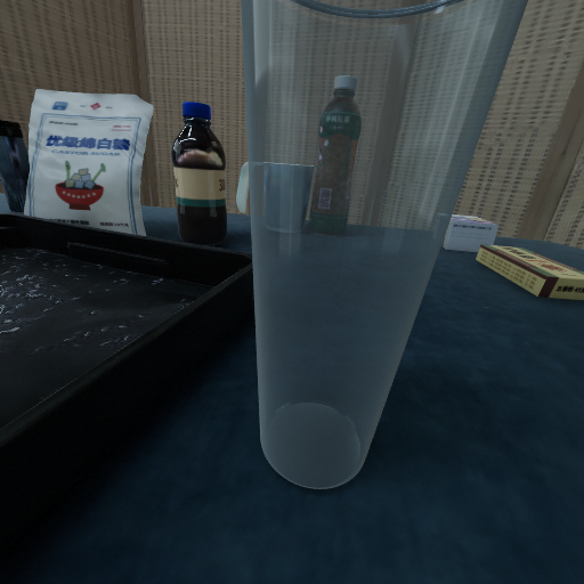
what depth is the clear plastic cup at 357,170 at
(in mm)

50 mm

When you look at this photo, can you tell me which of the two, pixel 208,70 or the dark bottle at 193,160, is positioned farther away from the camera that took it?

pixel 208,70

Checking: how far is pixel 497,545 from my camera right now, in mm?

87 mm

